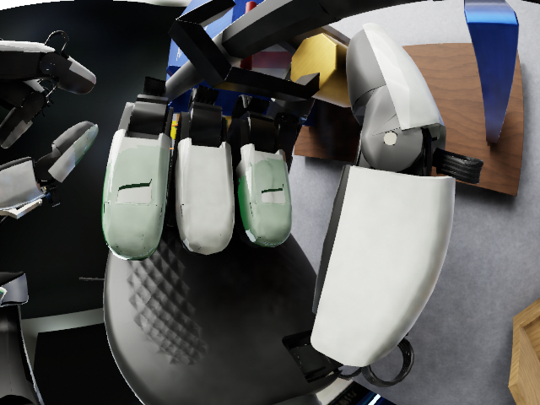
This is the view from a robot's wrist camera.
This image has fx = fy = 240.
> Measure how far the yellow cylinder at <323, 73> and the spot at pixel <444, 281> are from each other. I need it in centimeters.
15.0
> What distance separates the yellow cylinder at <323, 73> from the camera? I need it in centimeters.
7.4
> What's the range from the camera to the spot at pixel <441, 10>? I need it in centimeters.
9.2
